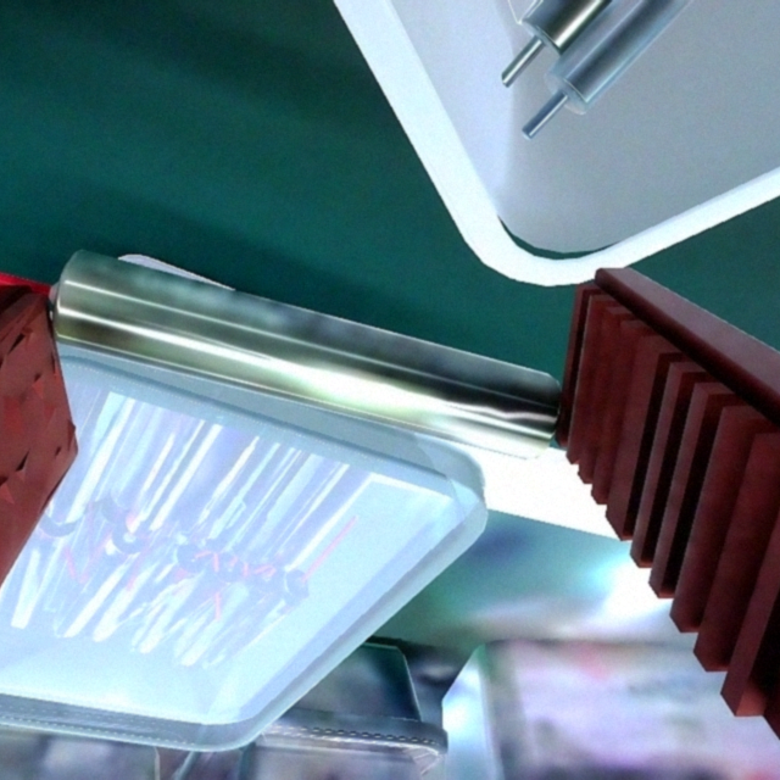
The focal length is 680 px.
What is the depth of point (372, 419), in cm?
8.3
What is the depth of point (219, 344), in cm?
7.7
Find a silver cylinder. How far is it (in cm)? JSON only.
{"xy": [180, 326], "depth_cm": 7.6}
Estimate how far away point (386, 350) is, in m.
0.080
